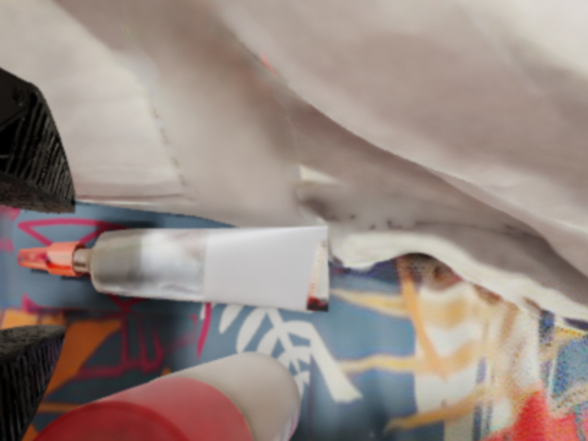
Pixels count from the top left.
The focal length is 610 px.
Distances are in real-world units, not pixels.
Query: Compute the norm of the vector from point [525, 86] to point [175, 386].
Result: 3.6 inches
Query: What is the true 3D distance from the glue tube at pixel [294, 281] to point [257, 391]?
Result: They're about 2.8 inches apart.
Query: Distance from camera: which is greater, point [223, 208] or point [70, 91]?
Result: The farther one is point [223, 208].
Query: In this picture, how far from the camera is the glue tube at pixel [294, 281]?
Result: That's 9.3 inches.
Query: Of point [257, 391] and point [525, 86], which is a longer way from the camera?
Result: Point [257, 391] is deeper.
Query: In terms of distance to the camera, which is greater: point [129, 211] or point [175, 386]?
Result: Point [129, 211] is further away.
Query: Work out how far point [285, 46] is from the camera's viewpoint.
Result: Roughly 5.0 inches.
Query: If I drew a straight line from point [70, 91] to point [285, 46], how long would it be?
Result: Around 3.9 inches, point to point.
